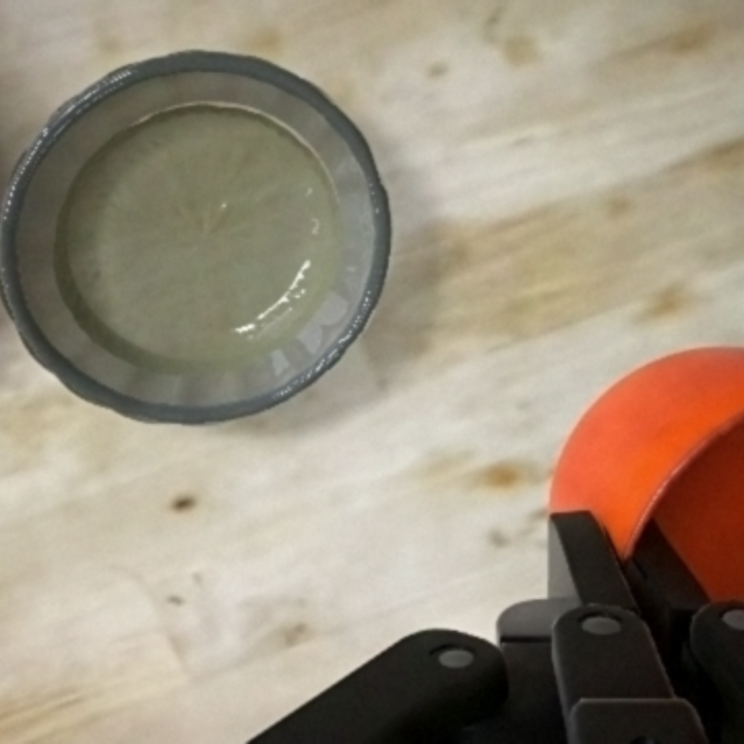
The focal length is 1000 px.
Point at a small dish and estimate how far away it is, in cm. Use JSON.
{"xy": [100, 286], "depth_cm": 26.5}
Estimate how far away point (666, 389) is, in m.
0.167
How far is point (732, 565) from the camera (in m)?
0.202
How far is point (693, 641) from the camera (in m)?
0.120
